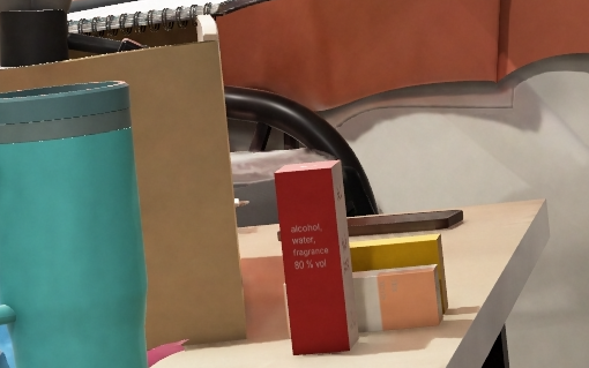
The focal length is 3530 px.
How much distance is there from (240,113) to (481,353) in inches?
49.22

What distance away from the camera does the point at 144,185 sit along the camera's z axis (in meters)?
2.71

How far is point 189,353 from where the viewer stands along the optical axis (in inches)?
105.39

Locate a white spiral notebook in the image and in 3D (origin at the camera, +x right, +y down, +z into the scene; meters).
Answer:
(216, 0), at (-0.067, -0.159, 3.057)

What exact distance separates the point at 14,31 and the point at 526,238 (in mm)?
633

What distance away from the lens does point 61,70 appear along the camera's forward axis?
106.59 inches

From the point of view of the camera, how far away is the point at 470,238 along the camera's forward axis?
3.28m

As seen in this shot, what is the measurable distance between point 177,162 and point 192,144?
0.02 m

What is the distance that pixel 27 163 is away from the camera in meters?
2.11

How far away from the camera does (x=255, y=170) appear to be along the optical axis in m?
3.90

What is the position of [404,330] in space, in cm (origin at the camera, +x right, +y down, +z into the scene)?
(8.3, 11.1, 267.7)

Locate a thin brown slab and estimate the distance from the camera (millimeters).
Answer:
(378,227), 3390 millimeters

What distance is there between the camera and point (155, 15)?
304.7 cm

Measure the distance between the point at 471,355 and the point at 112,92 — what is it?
0.60 meters

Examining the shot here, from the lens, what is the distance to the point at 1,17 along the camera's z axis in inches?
112.43

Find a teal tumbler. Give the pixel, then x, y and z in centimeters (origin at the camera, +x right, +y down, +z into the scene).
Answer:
(58,210), at (-14.1, 1.6, 211.0)

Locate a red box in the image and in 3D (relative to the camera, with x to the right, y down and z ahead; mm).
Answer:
(303, 223), at (6, 29, 2586)

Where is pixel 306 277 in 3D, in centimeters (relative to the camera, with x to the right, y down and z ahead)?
(0.9, 6.9, 259.0)
